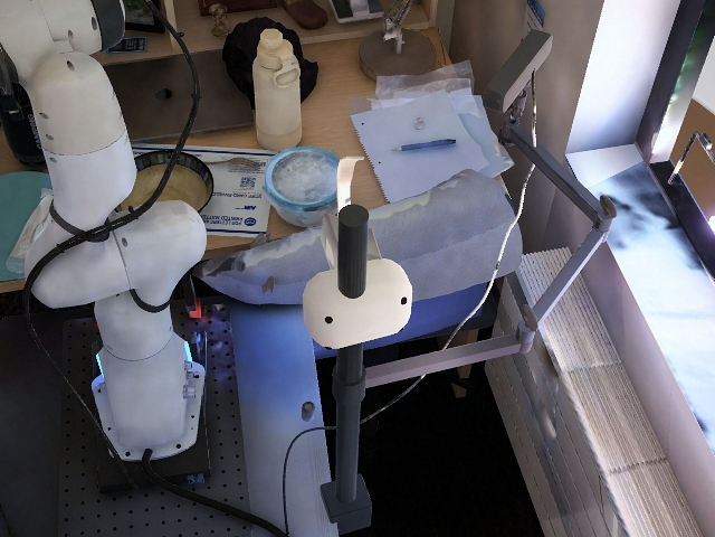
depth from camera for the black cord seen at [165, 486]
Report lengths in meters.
1.52

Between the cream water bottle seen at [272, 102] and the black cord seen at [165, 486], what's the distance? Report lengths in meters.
0.79

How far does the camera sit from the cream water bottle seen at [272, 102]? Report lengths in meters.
1.95

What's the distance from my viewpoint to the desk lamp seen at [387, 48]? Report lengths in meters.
2.22

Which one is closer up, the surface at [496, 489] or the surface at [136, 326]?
surface at [136, 326]

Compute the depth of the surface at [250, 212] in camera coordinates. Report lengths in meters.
1.94

